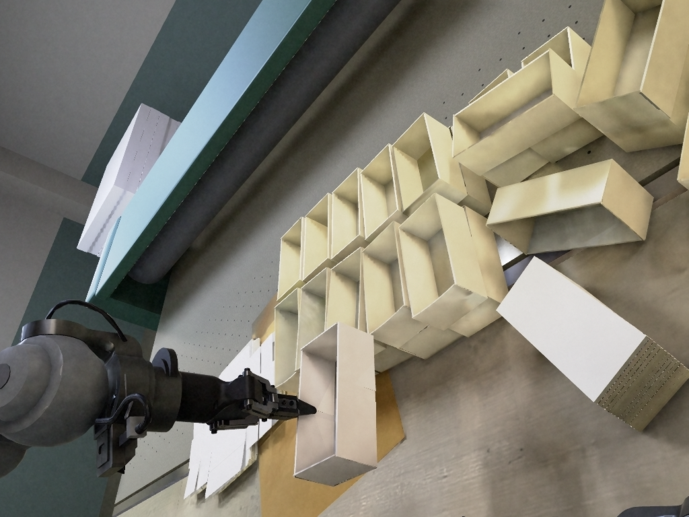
farther from camera (the spot at (330, 347) vs the spot at (360, 124)): the spot at (360, 124)
farther from camera (the tipped box at (586, 209) vs the spot at (230, 62)): the spot at (230, 62)
farther from camera (the spot at (399, 122) vs the spot at (562, 291)): the spot at (399, 122)
farther from camera (the spot at (427, 328) vs the spot at (652, 117)): the spot at (427, 328)
